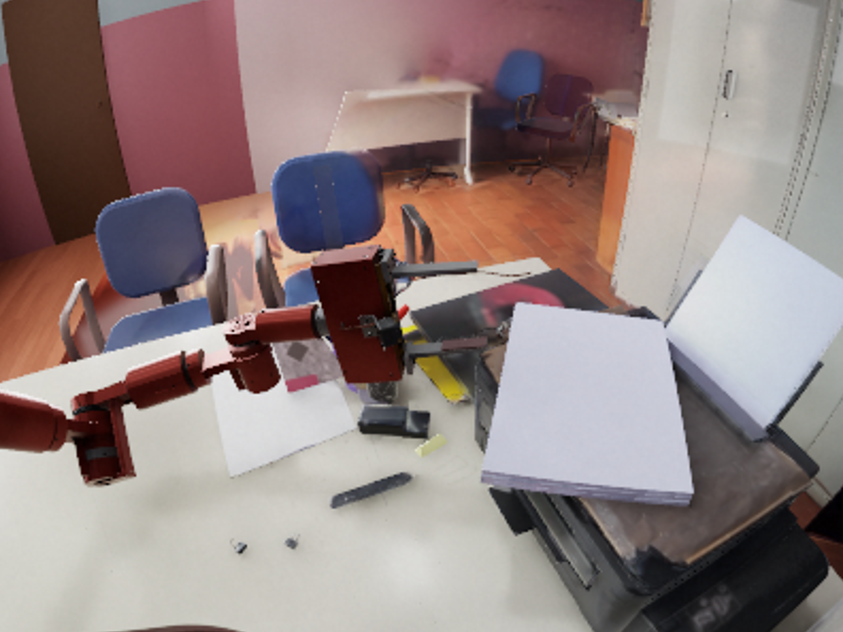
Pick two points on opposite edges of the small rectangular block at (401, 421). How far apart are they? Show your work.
Actual size ~ 11.0 cm
Edge pixels: (357, 417), (429, 424)
Size in pixels = sqrt((429 - 357)**2 + (424 - 417)**2) = 72 px
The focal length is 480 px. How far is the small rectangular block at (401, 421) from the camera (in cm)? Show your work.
Distance from the camera = focal length * actual size / size in pixels = 480 * 11.0 / 72 = 73.3 cm
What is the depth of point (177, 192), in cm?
136.0
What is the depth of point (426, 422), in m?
0.721
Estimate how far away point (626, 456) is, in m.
0.478
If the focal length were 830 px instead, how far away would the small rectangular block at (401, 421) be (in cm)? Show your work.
Distance from the camera = focal length * actual size / size in pixels = 830 * 11.0 / 72 = 126.8 cm
